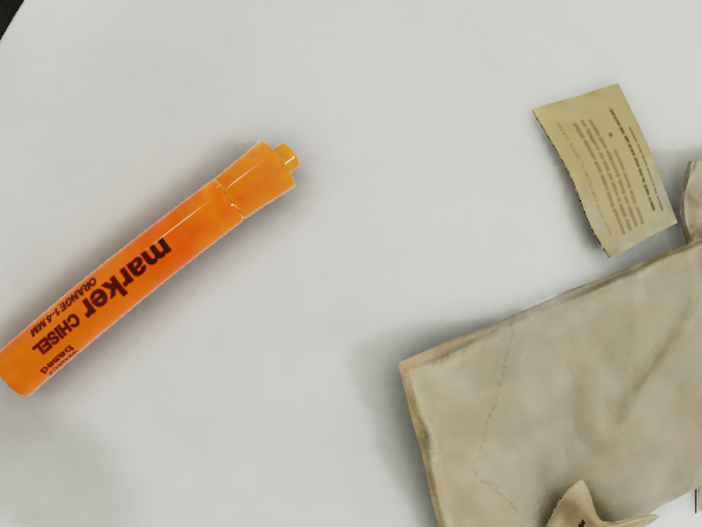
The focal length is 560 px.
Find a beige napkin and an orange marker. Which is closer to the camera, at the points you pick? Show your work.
Beige napkin: at (674, 360), depth ≈ 18.7 cm
Orange marker: at (67, 335), depth ≈ 16.7 cm
Compare the depths: 16.7 < 18.7
Answer: orange marker
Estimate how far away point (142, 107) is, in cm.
17.9
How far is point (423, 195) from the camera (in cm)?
18.6
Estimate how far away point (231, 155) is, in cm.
18.2
